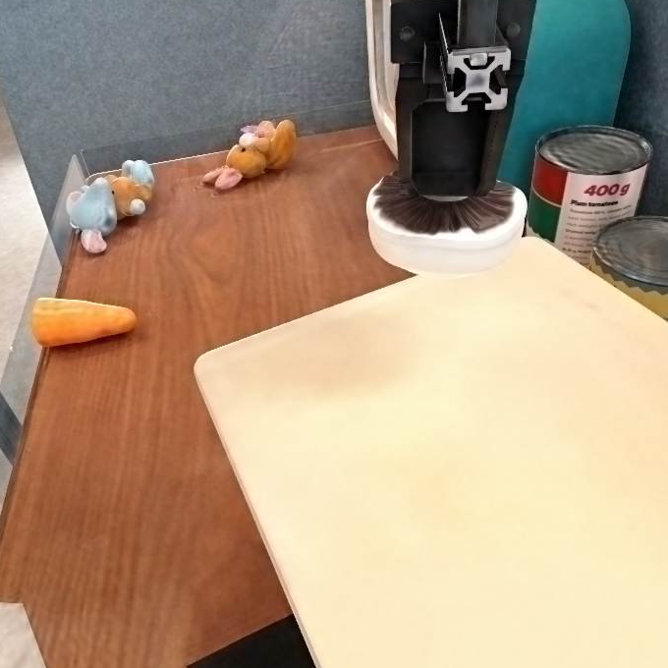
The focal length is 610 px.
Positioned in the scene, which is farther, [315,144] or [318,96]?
[318,96]

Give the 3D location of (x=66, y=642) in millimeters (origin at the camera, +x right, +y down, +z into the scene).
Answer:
(-107, 124, 246)

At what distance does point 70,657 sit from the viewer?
0.792 feet

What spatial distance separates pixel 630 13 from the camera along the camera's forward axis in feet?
1.240

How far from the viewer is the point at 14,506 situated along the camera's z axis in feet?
0.977

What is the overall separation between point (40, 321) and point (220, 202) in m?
0.196

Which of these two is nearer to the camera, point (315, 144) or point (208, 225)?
point (208, 225)

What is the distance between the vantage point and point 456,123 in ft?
0.474

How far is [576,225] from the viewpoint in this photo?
35.2 centimetres

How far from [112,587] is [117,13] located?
1.698 ft

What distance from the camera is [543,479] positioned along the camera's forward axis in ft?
0.539

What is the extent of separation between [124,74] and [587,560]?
0.591 m

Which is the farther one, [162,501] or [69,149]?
[69,149]

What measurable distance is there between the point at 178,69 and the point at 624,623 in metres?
0.596

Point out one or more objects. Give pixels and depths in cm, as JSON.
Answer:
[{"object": "toy bunny", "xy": [247, 152], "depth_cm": 52.5}, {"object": "light blue plush toy", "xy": [83, 209], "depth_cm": 47.3}, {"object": "carrot", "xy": [65, 316], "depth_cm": 37.0}]

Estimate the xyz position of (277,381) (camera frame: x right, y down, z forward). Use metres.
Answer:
(-0.019, 0.016, 0.201)

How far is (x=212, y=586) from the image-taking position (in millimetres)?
258

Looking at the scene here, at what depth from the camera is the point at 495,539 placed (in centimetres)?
15.3
